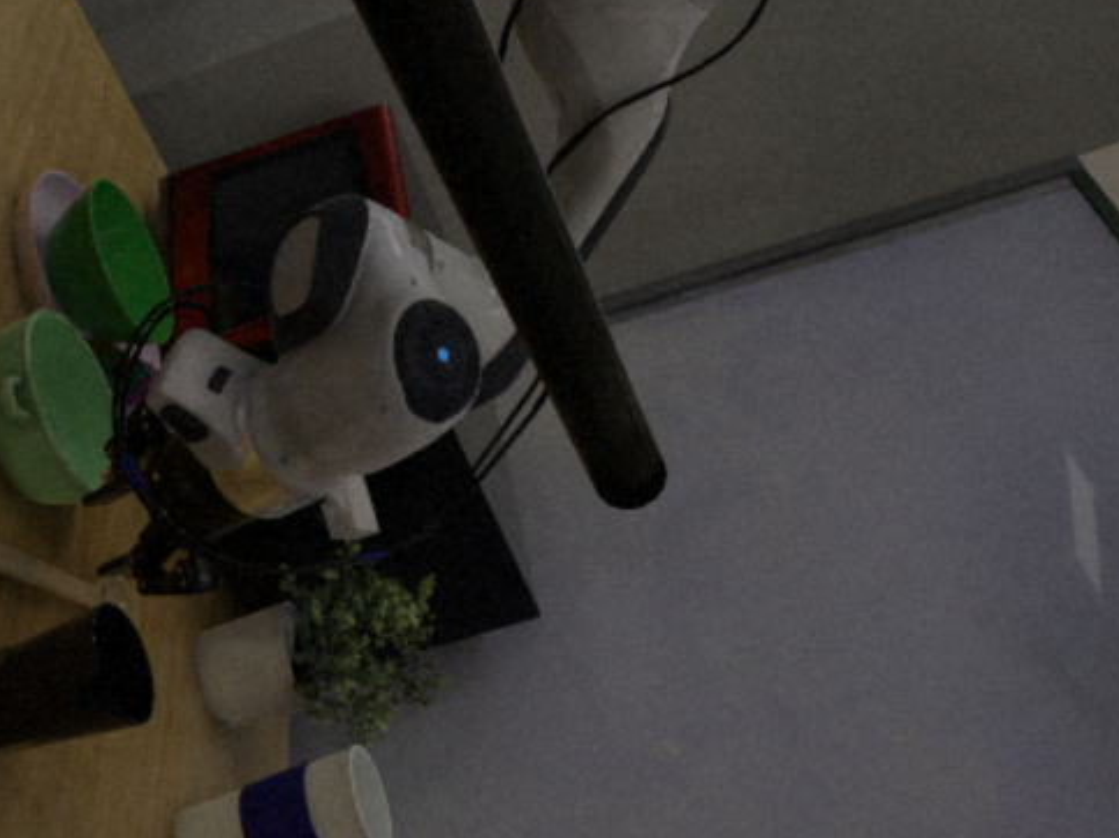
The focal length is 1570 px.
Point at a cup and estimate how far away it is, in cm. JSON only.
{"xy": [38, 677], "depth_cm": 92.6}
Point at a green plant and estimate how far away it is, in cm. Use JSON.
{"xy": [283, 670], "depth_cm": 140.1}
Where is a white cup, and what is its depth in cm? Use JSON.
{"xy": [295, 811], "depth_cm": 122.1}
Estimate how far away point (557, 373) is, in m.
0.46
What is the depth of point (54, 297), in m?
1.38
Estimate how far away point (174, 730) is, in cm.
133.5
